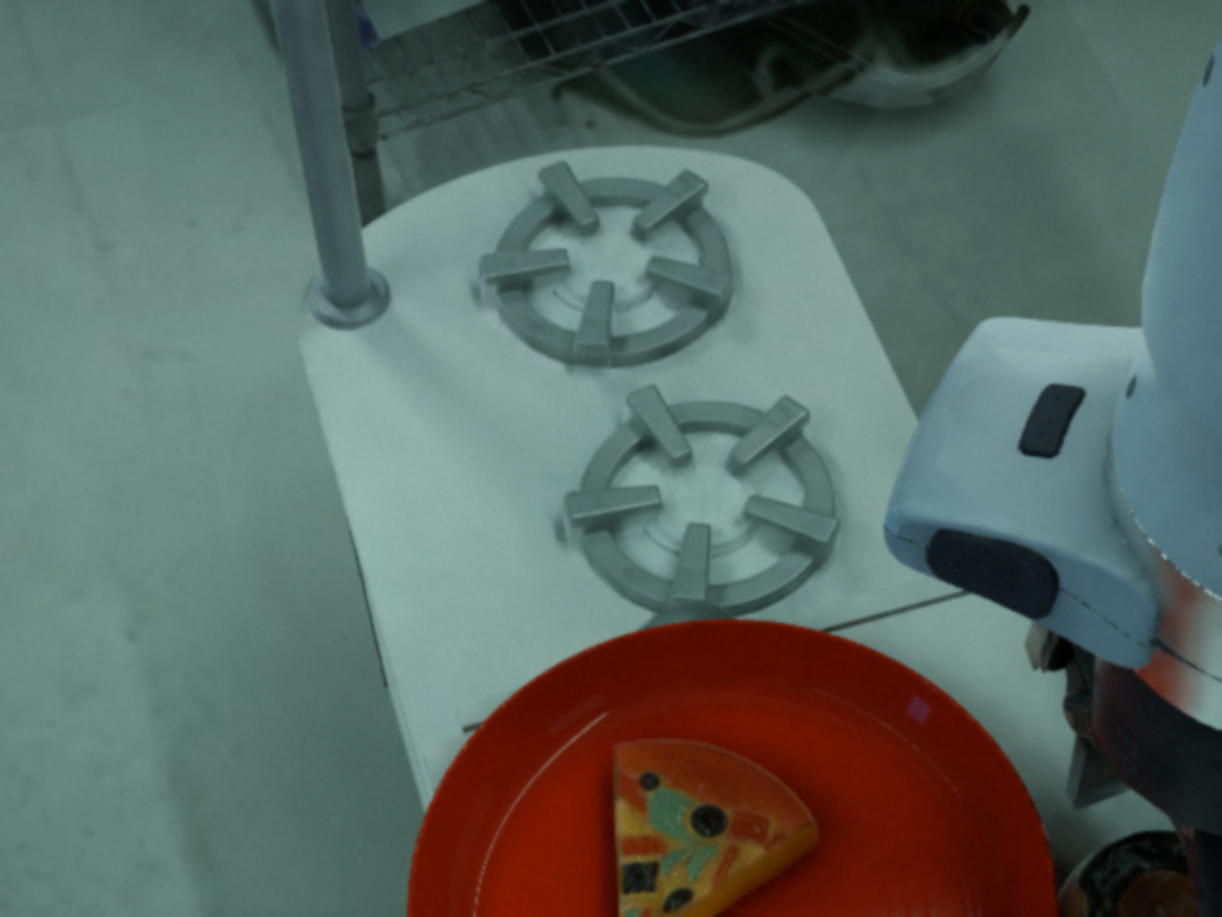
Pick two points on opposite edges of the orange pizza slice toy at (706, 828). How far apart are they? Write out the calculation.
True size ≈ 5.8 cm
Opposite edges: (614, 828), (816, 828)
Size in pixels = 816 - 614 = 202 px
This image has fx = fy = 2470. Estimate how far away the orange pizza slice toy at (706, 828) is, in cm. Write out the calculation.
Depth = focal length * true size / size in pixels = 2470 * 5.8 / 202 = 70.9 cm
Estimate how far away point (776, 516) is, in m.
1.231
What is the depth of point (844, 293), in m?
1.350
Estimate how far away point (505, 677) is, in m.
1.207
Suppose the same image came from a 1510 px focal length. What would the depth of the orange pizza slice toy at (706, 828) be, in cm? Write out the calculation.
Depth = focal length * true size / size in pixels = 1510 * 5.8 / 202 = 43.4 cm
